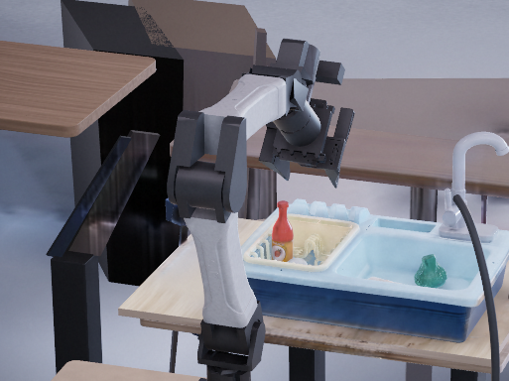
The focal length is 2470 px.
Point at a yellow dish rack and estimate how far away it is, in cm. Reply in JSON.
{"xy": [310, 233], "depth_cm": 385.0}
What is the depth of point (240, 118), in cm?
326.2
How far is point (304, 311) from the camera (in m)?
3.716
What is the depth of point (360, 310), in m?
3.681
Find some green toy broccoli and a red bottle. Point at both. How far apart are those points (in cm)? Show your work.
Green toy broccoli: pixel (433, 272), depth ≈ 374.5 cm
Red bottle: pixel (278, 251), depth ≈ 378.3 cm
Offset across the image ≈ 23.7 cm
Depth offset = 378.3 - 374.5 = 3.8 cm
Distance = √(offset across the image² + depth offset²) = √(23.7² + 3.8²) = 24.0 cm
